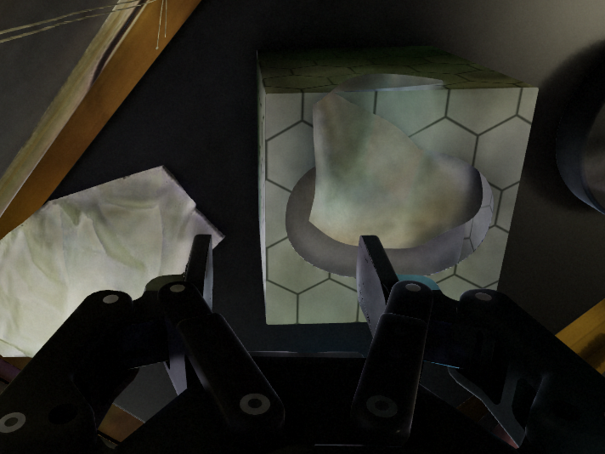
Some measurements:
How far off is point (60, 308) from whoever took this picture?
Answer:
roughly 37.3 cm
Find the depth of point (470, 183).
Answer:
roughly 24.4 cm
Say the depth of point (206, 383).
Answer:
roughly 11.5 cm
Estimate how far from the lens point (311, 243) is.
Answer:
roughly 26.7 cm
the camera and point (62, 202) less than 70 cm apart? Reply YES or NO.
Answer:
YES
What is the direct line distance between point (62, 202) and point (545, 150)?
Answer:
roughly 32.6 cm
